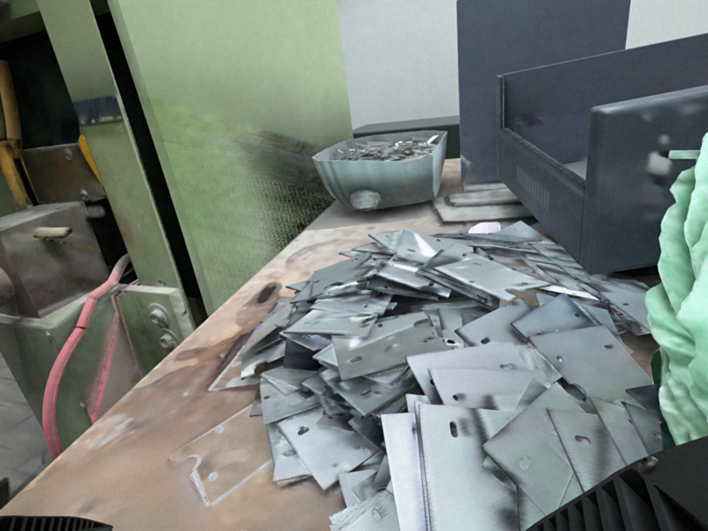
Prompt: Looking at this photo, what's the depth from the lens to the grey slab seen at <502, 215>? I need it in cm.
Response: 62.8

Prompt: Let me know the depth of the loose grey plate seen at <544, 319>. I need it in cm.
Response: 27.8

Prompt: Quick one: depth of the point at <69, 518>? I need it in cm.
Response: 19.4

